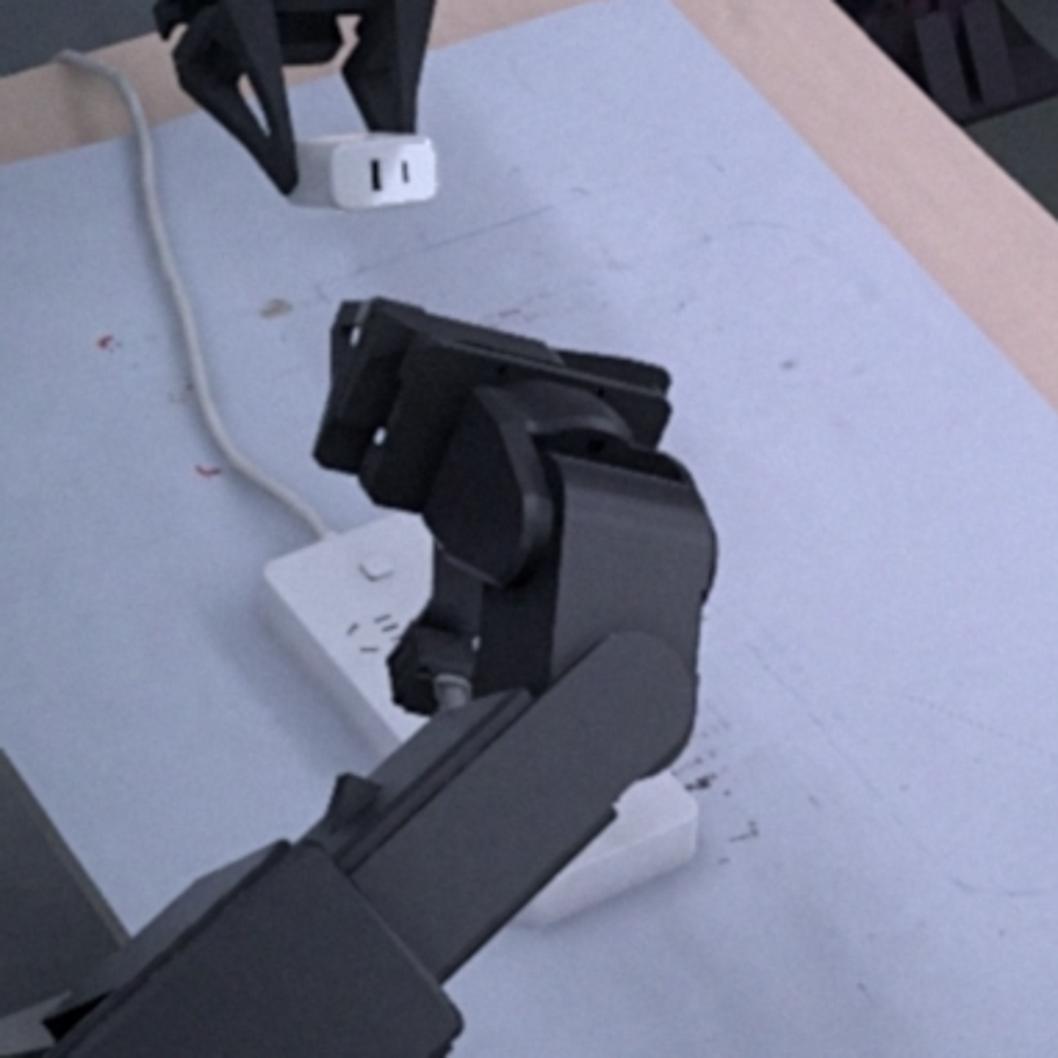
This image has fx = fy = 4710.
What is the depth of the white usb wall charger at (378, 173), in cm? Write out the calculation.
Physical size: about 5.7 cm
Edges: (299, 173), (440, 173)
Size in pixels = 440 - 299 = 141 px
Depth = focal length * physical size / size in pixels = 4710 * 5.7 / 141 = 190.4 cm
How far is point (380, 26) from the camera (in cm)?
193.8
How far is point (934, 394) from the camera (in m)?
2.150
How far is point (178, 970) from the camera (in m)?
1.444
